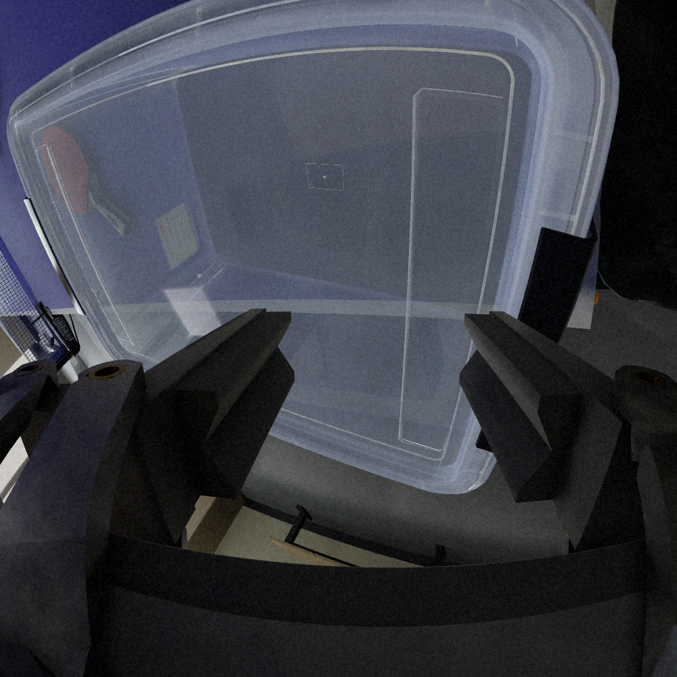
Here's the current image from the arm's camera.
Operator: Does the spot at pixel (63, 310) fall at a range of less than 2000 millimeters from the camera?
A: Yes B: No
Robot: A
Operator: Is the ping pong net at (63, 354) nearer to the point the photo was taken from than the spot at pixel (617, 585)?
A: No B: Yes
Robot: A
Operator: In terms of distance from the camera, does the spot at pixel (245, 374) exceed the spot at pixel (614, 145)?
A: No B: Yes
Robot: A
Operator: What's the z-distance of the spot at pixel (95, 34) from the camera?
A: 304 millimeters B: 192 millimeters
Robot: A
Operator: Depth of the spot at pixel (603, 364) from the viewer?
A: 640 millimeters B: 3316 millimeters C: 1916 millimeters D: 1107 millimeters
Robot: D
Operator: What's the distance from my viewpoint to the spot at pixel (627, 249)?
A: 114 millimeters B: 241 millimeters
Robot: B
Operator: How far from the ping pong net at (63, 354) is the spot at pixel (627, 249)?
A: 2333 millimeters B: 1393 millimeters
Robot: B
